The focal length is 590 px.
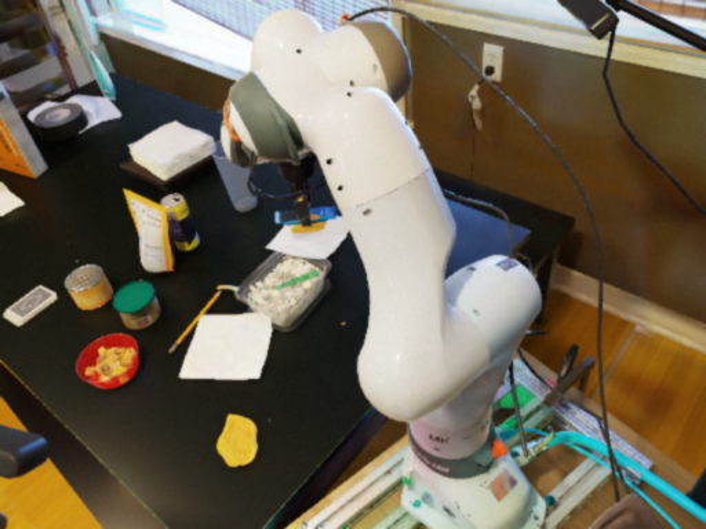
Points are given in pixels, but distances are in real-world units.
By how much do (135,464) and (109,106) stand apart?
1.40 metres

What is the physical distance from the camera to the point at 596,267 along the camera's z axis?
2078 millimetres

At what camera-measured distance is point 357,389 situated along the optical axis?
1101 millimetres

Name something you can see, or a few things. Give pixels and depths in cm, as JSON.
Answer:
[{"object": "white napkin", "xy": [219, 356], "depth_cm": 119.0}]

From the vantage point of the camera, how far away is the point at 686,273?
185.8 cm

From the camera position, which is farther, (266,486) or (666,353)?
(666,353)

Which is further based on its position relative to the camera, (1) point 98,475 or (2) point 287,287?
(1) point 98,475

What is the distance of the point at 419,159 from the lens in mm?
610

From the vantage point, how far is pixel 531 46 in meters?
1.75

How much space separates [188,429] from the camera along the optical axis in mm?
1074

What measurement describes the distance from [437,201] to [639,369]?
161.7 cm

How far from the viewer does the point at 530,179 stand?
204.3 centimetres

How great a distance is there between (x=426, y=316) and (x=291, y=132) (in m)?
0.24

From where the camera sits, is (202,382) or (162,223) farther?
(162,223)

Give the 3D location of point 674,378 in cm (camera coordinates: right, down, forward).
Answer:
(103.5, 36.6, 189.9)

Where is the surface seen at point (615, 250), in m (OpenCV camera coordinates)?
(0.881, -0.049, 1.981)

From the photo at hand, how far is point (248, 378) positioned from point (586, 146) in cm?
129.3

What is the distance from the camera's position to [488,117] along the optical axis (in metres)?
2.00
